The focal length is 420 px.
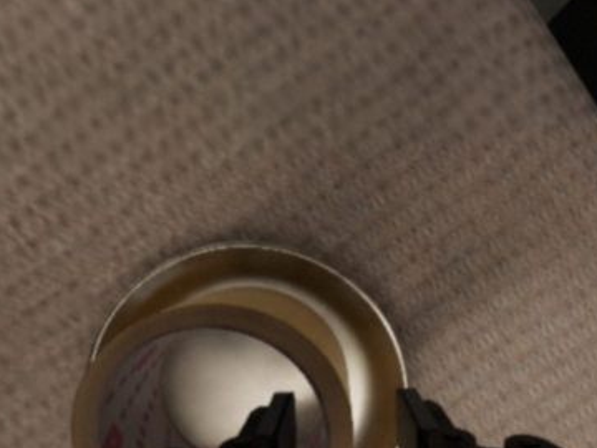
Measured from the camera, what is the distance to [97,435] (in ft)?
0.450

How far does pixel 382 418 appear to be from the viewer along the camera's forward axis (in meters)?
0.174

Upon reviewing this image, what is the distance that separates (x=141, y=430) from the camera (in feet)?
0.535

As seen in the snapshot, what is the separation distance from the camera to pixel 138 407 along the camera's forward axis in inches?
6.51

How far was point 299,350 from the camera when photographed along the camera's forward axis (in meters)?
0.131

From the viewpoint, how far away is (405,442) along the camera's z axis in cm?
12.0

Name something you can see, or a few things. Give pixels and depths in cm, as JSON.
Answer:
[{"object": "yellow tape roll", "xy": [138, 413], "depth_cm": 16.4}]
